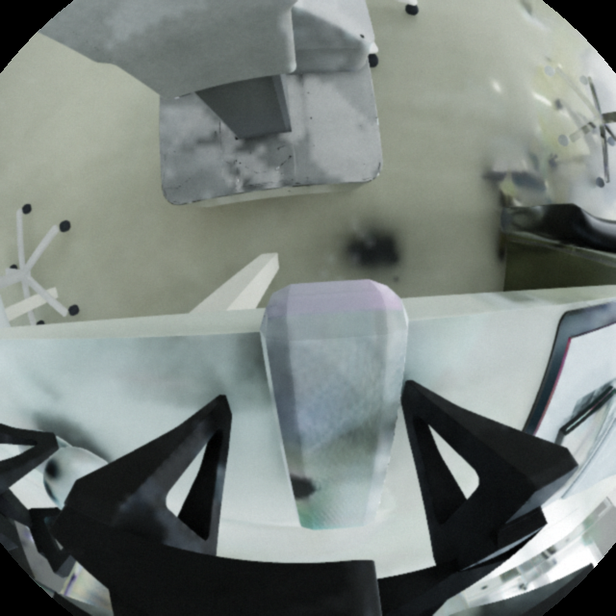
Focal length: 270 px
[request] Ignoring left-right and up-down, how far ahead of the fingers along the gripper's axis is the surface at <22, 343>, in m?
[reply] ~0.006 meters
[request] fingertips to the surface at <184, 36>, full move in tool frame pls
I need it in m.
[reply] Left: 0.103 meters; up: 0.237 meters; forward: 0.118 meters
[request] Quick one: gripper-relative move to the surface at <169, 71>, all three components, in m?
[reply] Left: 0.139 meters; up: 0.229 meters; forward: 0.167 meters
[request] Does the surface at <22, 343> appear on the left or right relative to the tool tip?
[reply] Left
